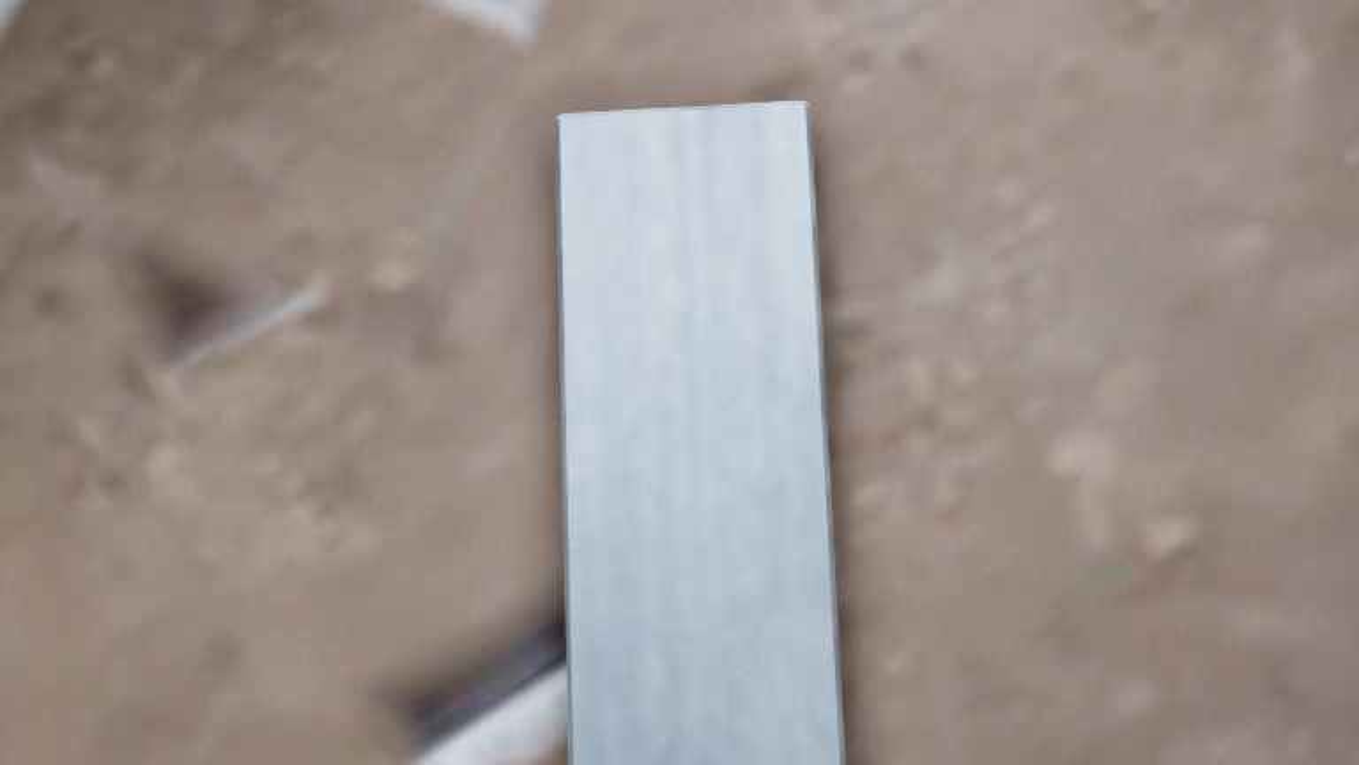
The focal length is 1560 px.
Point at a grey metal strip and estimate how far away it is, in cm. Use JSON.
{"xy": [687, 526], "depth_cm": 13.9}
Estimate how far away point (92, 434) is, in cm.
14.8
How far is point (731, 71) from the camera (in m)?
0.151
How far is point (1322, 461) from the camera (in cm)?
14.0
